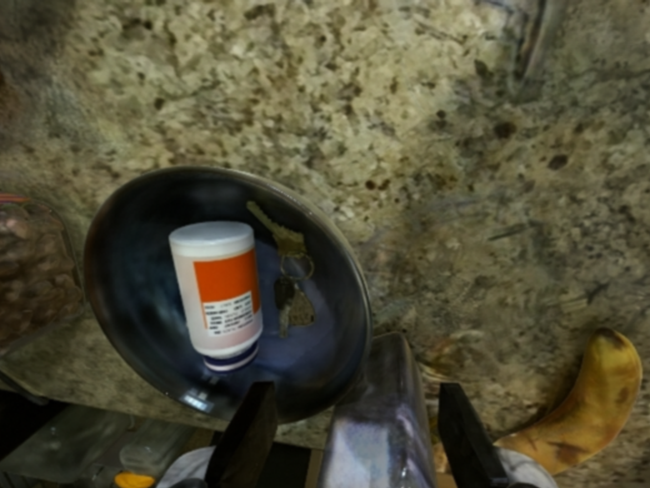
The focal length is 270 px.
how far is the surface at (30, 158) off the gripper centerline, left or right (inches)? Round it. 10 to the left
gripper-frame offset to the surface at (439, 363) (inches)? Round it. 3 to the right; 3 down; 5 forward
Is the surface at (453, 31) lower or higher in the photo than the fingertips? higher
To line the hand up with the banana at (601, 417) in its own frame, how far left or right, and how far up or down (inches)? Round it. 7 to the right; 3 down
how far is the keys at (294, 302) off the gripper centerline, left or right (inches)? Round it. 2 to the left
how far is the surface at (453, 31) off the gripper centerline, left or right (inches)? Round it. 2 to the right
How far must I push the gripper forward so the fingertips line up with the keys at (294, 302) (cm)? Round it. 11
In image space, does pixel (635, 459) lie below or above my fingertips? below
